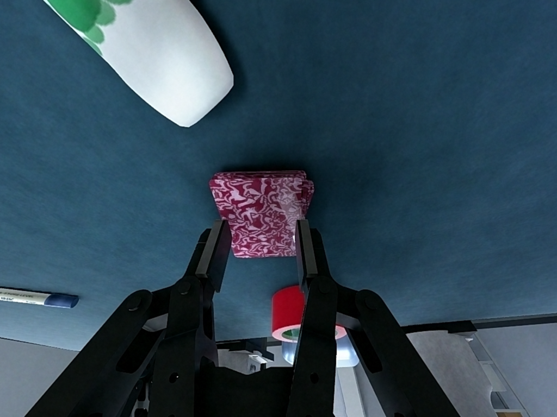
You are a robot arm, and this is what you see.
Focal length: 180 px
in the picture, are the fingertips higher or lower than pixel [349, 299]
higher

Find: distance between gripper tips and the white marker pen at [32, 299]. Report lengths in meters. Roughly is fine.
0.37 m

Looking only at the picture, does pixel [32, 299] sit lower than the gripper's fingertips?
yes

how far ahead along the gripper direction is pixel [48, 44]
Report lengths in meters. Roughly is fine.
0.04 m

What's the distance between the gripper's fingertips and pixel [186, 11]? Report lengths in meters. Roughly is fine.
0.10 m

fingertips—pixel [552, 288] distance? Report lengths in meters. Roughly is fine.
0.43 m

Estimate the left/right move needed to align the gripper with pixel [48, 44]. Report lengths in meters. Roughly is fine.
left 0.09 m

